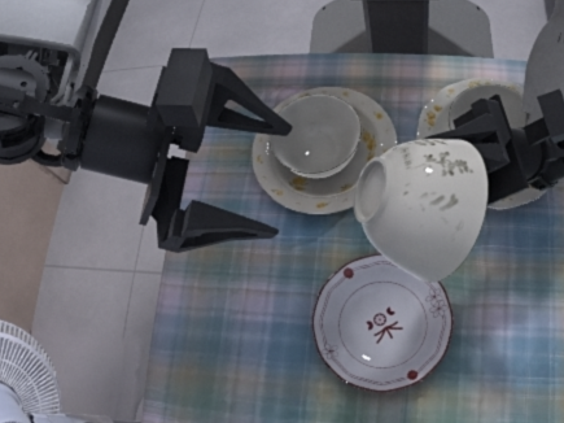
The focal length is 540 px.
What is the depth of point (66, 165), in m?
0.340
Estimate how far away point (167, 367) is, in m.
0.737
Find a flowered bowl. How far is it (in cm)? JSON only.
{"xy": [407, 210], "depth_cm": 40.9}
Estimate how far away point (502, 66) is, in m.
0.818
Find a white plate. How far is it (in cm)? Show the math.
Position in the image: (392, 309)
Endpoints: (317, 296), (443, 356)
Size in pixels = √((443 − 317)² + (356 − 296)²) = 140 px
Physical size ≈ 18.2 cm
Distance = focal length × physical size / size in pixels = 540 × 18.2 / 140 = 70.2 cm
